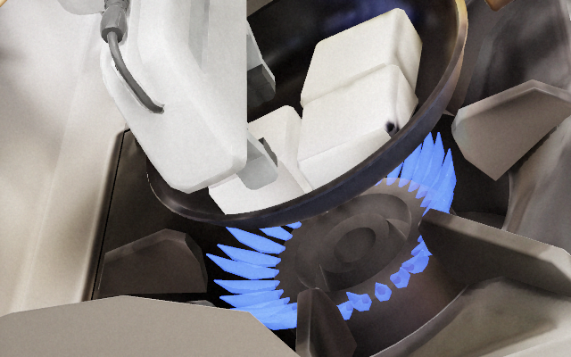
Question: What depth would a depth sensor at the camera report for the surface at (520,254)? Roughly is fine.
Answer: approximately 0.60 m

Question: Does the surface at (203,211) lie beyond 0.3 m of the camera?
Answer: yes

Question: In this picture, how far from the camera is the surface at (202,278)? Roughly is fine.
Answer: approximately 0.77 m

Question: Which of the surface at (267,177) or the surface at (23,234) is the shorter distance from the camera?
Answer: the surface at (267,177)

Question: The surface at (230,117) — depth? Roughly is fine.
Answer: approximately 0.62 m

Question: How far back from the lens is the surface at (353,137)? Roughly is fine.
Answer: approximately 0.68 m

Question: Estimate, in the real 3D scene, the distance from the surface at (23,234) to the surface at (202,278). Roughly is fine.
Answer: approximately 0.14 m

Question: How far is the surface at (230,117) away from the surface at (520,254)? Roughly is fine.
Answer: approximately 0.14 m

